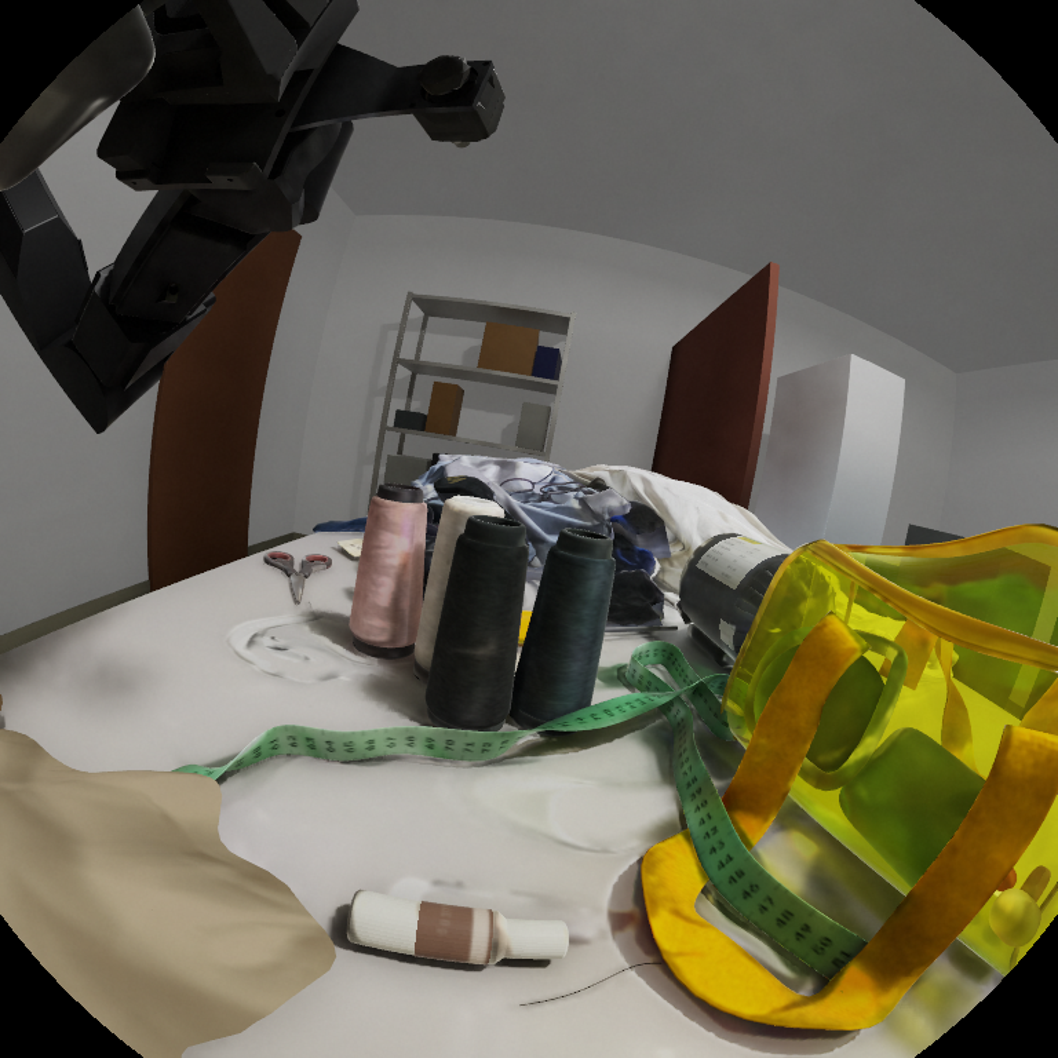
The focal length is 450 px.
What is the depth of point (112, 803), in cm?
7.1
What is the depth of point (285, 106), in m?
0.091
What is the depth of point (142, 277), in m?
0.185
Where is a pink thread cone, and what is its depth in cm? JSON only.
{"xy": [374, 615], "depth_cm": 29.1}
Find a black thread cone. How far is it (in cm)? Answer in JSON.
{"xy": [466, 661], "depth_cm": 22.4}
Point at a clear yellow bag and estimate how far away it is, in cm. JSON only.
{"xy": [889, 666], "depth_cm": 15.4}
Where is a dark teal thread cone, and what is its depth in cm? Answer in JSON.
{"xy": [573, 561], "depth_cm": 23.7}
